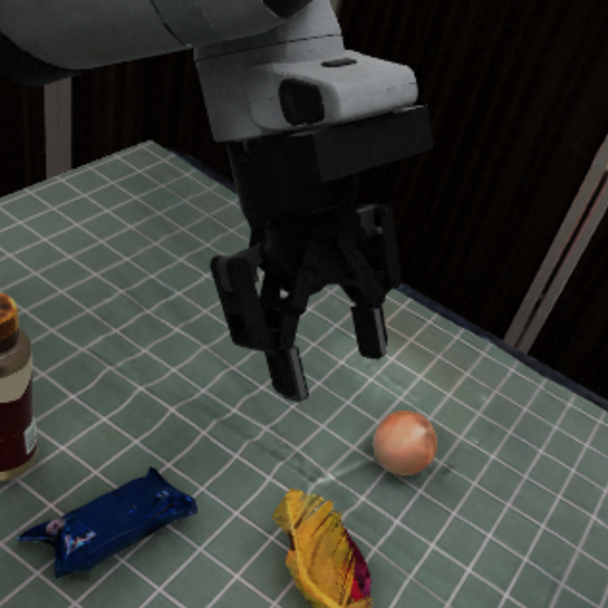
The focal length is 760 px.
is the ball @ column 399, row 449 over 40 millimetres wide yes
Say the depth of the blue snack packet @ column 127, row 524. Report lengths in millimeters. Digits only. 608
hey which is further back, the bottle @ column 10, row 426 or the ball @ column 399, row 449 ball
